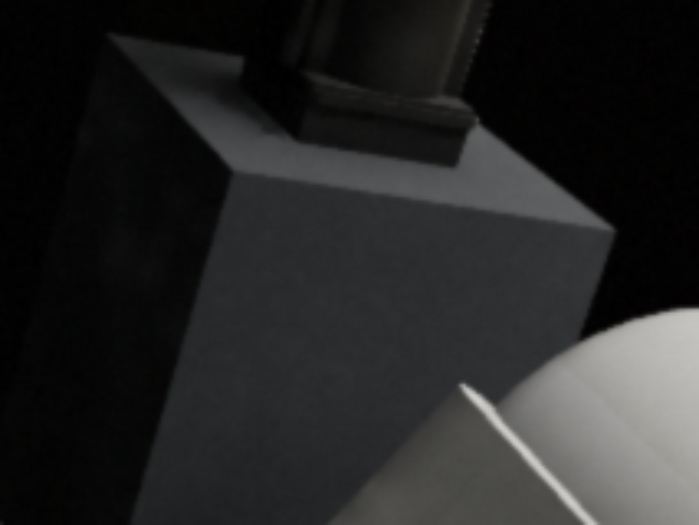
Give me the range from the camera to the spot at pixel <103, 241>. Tell me briefly.
Estimated at 28.8 inches.
Give me the range from the camera to the spot at pixel <359, 434>. Tell me briefly.
Estimated at 27.5 inches.
Give me the range from the camera to the spot at pixel <684, 431>. Tell me briefly.
Estimated at 20.8 inches.
Give me the range from the camera to the spot at pixel <319, 211>. Tell me briefly.
Estimated at 25.9 inches.
Give me the range from the camera to the spot at pixel <352, 326>. Tell me briefly.
Estimated at 26.8 inches.
Give me the range from the camera to the spot at pixel <175, 129>. Tell me briefly.
Estimated at 27.0 inches.
